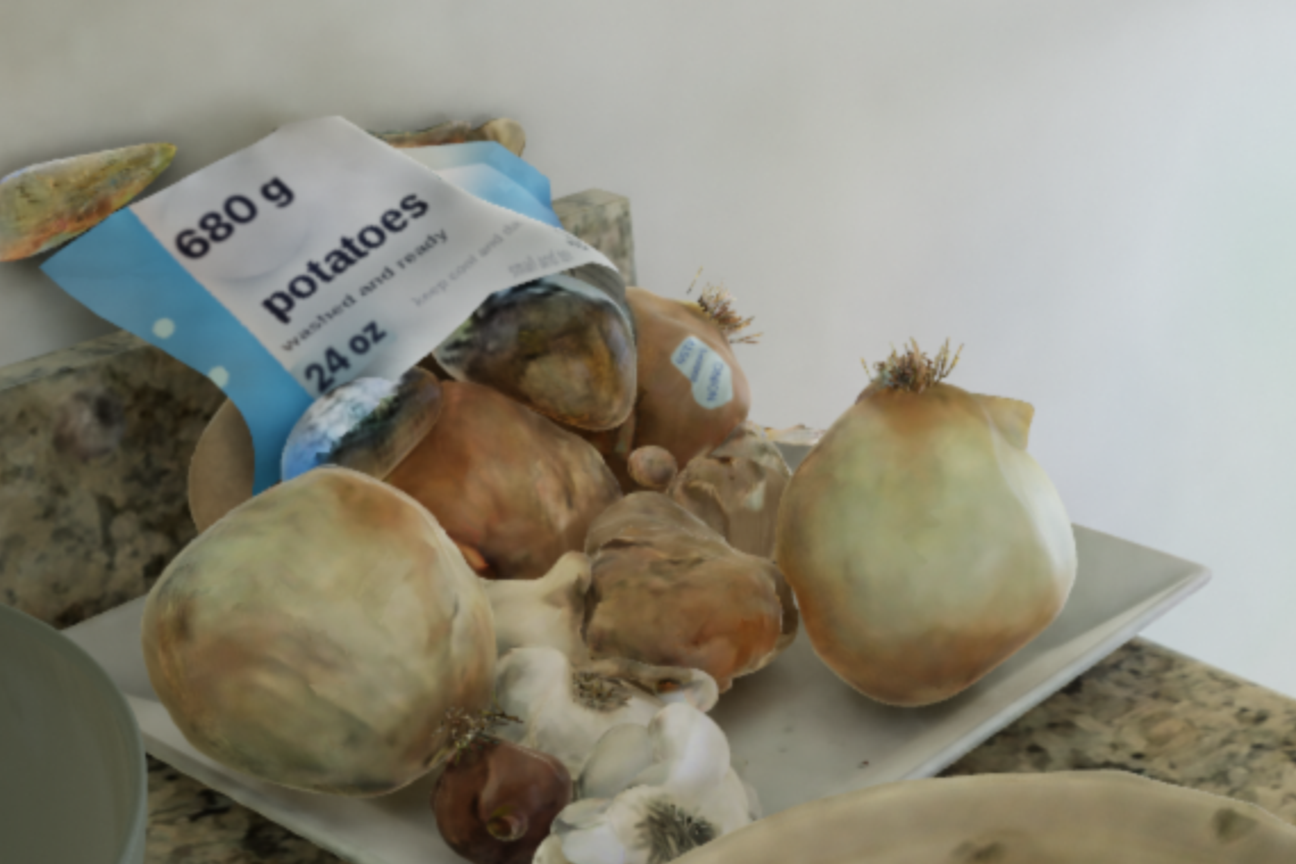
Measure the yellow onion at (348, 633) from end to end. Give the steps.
True size ~ 8.9 cm
Opposite edges: (173, 721), (472, 572)
Apparent size = sqrt((472 - 173)**2 + (721 - 572)**2) = 334 px
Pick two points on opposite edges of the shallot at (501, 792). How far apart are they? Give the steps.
True size ~ 3.5 cm
Opposite edges: (463, 858), (529, 745)
Apparent size = sqrt((529 - 463)**2 + (858 - 745)**2) = 131 px
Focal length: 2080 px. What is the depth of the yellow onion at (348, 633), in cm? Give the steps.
Depth = focal length * true size / apparent size = 2080 * 8.9 / 334 = 55.4 cm
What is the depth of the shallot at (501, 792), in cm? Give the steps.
Depth = focal length * true size / apparent size = 2080 * 3.5 / 131 = 55.6 cm
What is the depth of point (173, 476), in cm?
68.7
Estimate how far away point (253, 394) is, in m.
0.619
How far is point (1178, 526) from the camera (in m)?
1.214
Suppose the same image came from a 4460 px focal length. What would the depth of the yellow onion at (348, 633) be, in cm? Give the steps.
Depth = focal length * true size / apparent size = 4460 * 8.9 / 334 = 118.8 cm
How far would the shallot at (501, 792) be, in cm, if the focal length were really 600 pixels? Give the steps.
Depth = focal length * true size / apparent size = 600 * 3.5 / 131 = 16.0 cm
